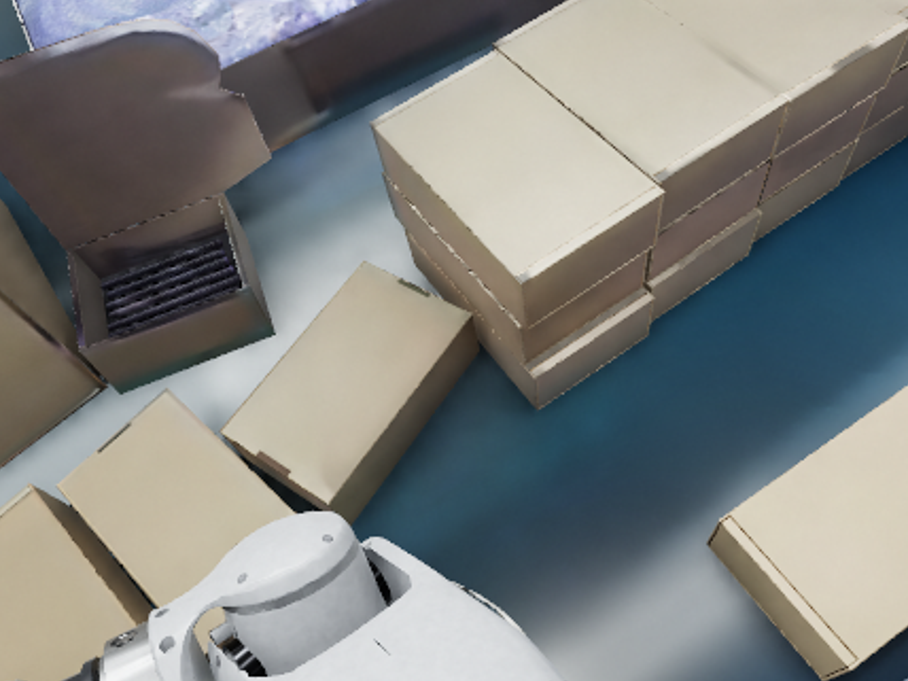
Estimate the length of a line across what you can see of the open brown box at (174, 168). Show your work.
True size ~ 20.5 cm
Edge pixels: (55, 236), (256, 123)
Size in the image = sqrt((256 - 55)**2 + (236 - 123)**2) = 231 px
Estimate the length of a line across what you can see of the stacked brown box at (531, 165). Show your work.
True size ~ 12.4 cm
Edge pixels: (447, 241), (581, 121)
Size in the image = sqrt((581 - 447)**2 + (241 - 121)**2) = 180 px
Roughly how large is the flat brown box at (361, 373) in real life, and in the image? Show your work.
True size ~ 18.8 cm
Edge pixels: (282, 482), (424, 290)
Size in the image = sqrt((424 - 282)**2 + (482 - 290)**2) = 239 px
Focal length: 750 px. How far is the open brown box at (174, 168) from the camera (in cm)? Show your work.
Depth = focal length * true size / size in the image = 750 * 20.5 / 231 = 66.6 cm
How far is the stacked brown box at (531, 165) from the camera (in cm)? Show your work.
Depth = focal length * true size / size in the image = 750 * 12.4 / 180 = 51.7 cm
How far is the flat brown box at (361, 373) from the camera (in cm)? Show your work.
Depth = focal length * true size / size in the image = 750 * 18.8 / 239 = 59.0 cm
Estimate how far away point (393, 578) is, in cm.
39.3
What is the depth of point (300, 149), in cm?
79.1
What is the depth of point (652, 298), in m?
0.579
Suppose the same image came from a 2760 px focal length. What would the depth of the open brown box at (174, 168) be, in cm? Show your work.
Depth = focal length * true size / size in the image = 2760 * 20.5 / 231 = 244.9 cm
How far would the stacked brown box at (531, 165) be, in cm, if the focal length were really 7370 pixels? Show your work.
Depth = focal length * true size / size in the image = 7370 * 12.4 / 180 = 507.7 cm
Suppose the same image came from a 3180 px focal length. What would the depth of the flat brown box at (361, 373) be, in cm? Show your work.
Depth = focal length * true size / size in the image = 3180 * 18.8 / 239 = 250.1 cm
